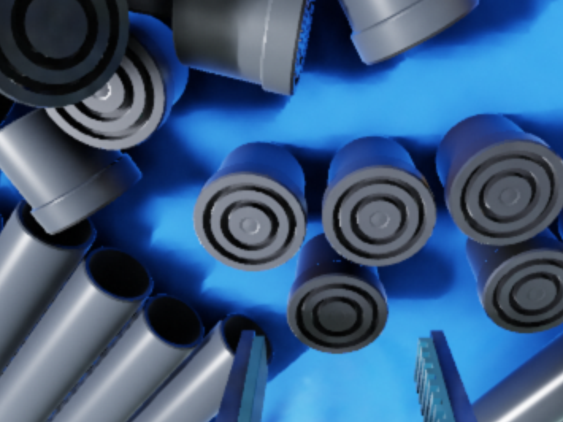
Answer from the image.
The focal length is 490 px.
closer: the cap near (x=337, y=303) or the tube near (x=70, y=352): The cap.
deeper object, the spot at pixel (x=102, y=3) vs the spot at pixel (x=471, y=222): The spot at pixel (x=471, y=222).
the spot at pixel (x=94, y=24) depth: 10.5 cm.
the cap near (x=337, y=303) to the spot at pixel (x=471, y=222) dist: 4.8 cm.
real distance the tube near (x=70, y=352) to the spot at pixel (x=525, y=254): 15.6 cm.
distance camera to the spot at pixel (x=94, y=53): 10.6 cm.
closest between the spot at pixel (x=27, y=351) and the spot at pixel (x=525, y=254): The spot at pixel (x=525, y=254).
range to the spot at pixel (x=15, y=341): 18.6 cm.
